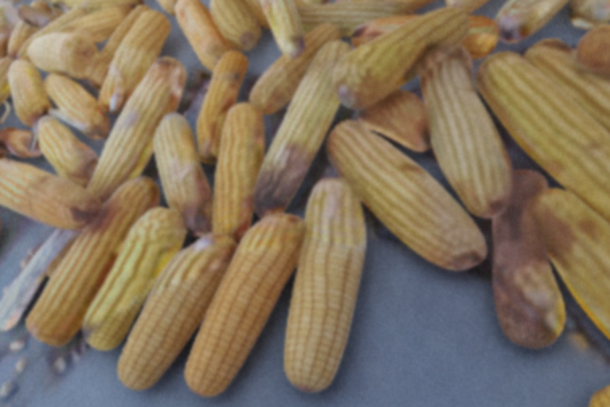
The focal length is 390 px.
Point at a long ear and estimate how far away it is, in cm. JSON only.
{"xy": [594, 152], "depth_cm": 28.3}
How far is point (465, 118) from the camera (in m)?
0.327
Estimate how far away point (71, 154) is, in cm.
43.1
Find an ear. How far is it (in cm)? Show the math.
Position in the image: (183, 301)
Endpoints: (148, 297), (200, 322)
Apparent size = √((200 − 148)² + (322 − 297)²) = 58 px
Physical size ≈ 4.5 cm
Depth = focal length × physical size ÷ apparent size = 390 × 4.5 ÷ 58 = 30.3 cm
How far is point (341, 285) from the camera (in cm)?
27.1
